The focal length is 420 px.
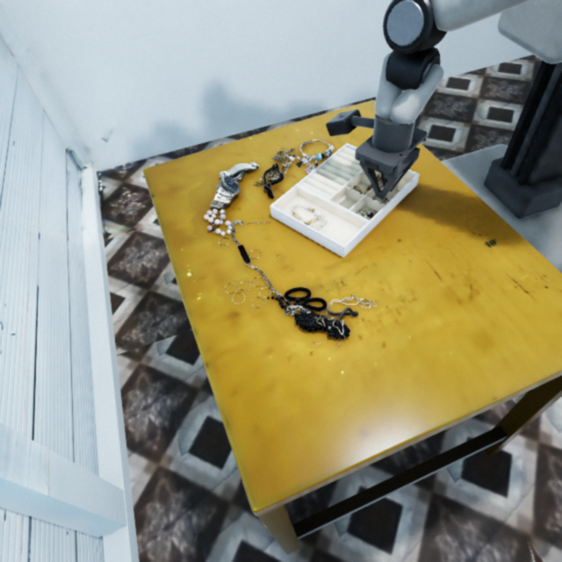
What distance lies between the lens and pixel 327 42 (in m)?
1.611

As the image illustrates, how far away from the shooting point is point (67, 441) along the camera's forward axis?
854 millimetres

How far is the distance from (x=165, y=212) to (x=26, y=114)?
2.723 feet

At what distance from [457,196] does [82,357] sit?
947mm

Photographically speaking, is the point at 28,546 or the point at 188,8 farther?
the point at 188,8

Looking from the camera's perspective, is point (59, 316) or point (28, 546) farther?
point (59, 316)

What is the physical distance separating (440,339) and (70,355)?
851mm

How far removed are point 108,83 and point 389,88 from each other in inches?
48.79

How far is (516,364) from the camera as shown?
52.7cm

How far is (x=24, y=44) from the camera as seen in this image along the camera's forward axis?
4.275 ft

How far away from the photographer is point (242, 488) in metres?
0.933

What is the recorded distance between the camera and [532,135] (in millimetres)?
974

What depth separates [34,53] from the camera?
132.9 cm

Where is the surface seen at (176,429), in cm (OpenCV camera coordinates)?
(-25.3, 36.2, 102.5)

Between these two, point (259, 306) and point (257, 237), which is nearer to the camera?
point (259, 306)

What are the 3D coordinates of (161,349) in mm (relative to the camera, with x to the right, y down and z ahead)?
(-332, 189, 1167)

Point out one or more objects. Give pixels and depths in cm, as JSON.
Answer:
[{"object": "white jewelry tray", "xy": [343, 233], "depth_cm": 68.4}, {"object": "silver wristwatch", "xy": [228, 183], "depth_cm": 75.1}, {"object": "pale bead bracelet", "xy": [295, 205], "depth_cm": 72.2}, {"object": "silver chain", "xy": [245, 255], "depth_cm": 67.4}, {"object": "black cord jewelry", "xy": [275, 173], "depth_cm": 78.9}]

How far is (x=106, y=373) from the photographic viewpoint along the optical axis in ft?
3.548
